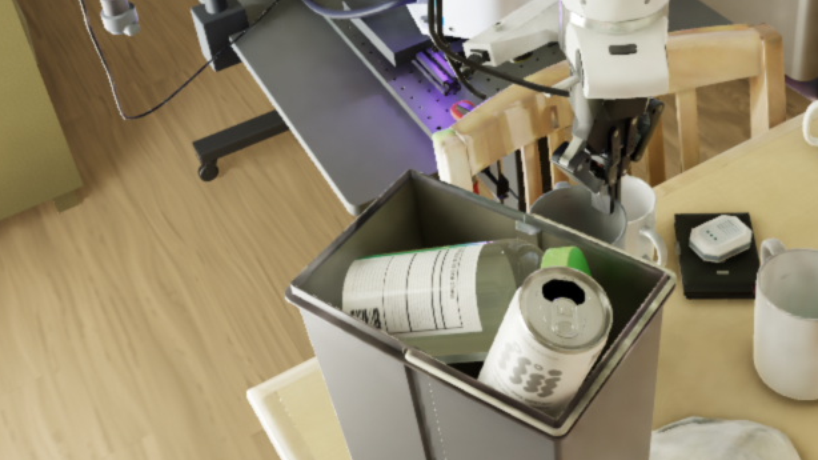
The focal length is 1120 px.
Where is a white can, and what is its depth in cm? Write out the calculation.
Location: (540, 370)
Edge pixels: (519, 401), (583, 272)
Size in the image = √((583 - 519)² + (401 - 272)²) = 144 px
Physical size ≈ 8.8 cm
Depth = focal length · physical size / size in the image = 1120 · 8.8 / 144 = 68.4 cm
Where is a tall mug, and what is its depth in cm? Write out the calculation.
Location: (802, 288)
Edge pixels: (794, 398), (814, 249)
Size in the image = √((814 - 794)² + (398 - 249)²) = 150 px
Physical size ≈ 13.9 cm
Depth = focal length · physical size / size in the image = 1120 · 13.9 / 150 = 103.8 cm
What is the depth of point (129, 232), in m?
2.53
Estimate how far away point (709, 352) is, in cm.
111.0
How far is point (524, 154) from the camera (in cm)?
133.8
